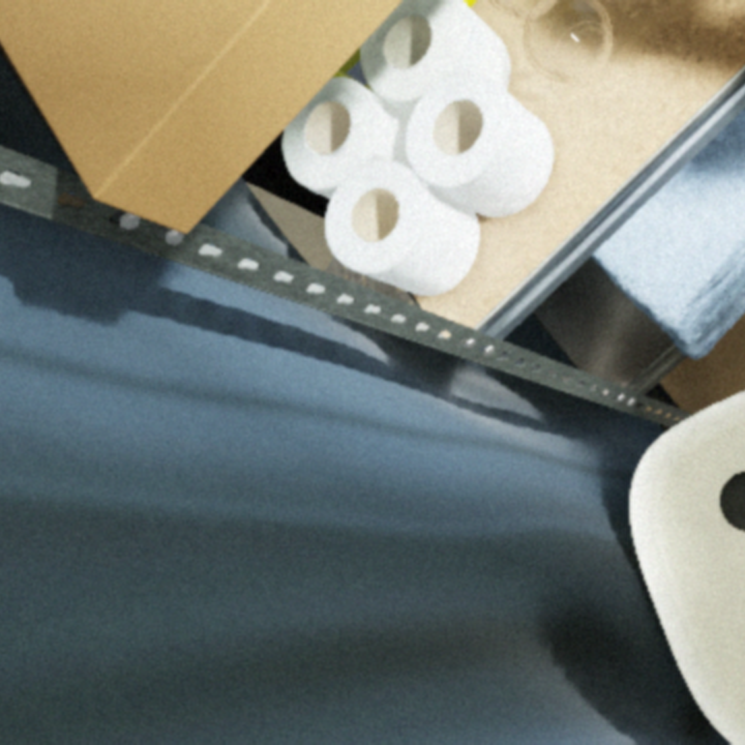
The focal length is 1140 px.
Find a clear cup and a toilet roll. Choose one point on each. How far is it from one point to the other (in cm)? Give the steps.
Clear cup: pixel (578, 52), depth ≈ 98.4 cm
Toilet roll: pixel (396, 230), depth ≈ 99.9 cm
Difference in the image plane ≈ 21.9 cm
Depth difference = 99.9 − 98.4 = 1.5 cm
Distance = √(difference in the image plane² + depth difference²) = √(21.9² + 1.5²) = 22.0 cm
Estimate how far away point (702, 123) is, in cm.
100.3
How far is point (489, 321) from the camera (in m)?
1.055
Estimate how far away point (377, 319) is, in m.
0.937
